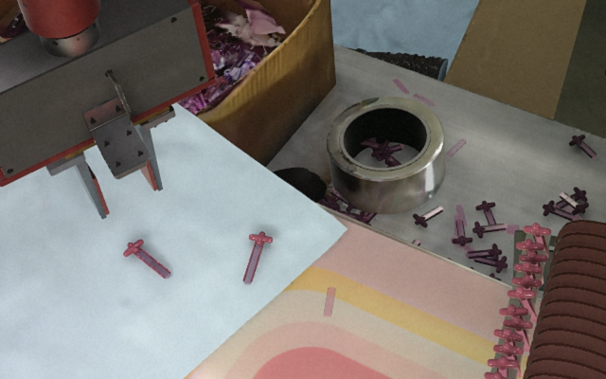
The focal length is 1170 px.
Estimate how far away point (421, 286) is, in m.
0.819
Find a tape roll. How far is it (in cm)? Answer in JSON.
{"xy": [383, 116], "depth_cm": 109.2}
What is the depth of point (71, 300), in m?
0.843
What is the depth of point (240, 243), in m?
0.860
